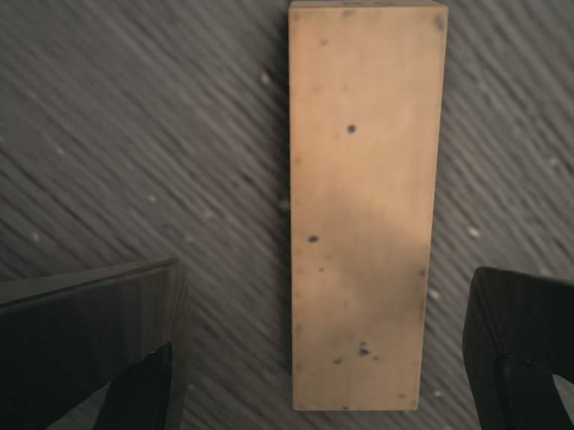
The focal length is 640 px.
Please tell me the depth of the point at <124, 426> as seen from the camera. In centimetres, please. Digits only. 8.0
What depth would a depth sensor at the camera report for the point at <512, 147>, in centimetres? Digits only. 11.9
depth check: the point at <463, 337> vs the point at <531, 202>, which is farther point at <531, 202>
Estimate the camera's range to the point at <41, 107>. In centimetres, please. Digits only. 11.8
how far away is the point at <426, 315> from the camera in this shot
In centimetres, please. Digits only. 13.3
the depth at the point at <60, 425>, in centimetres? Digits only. 14.5
